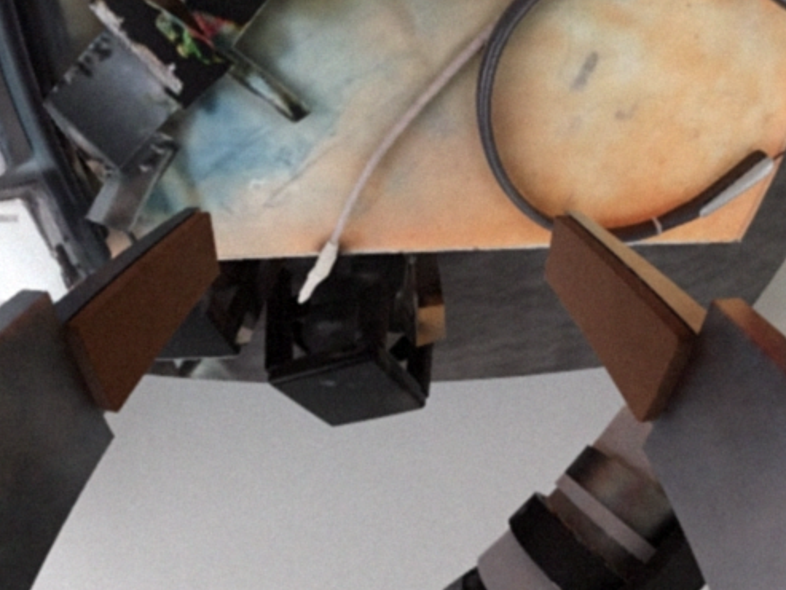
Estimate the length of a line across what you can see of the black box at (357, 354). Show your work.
True size ≈ 47.8 cm
Endpoints: (264, 338), (431, 368)
Size in the image = √((431 - 264)² + (368 - 338)²) = 170 px
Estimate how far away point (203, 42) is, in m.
0.121
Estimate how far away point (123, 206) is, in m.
0.155
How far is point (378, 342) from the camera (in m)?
0.907
